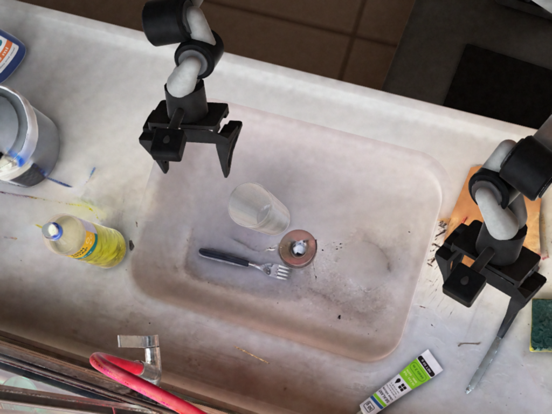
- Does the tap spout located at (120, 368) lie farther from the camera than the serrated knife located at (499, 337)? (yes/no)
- No.
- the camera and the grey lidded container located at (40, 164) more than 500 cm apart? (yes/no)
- No.
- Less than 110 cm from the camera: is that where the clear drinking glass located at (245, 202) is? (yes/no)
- No.
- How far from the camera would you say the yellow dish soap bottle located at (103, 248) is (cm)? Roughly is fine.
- 253 cm.
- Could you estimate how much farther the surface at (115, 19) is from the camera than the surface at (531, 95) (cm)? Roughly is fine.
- 49 cm.
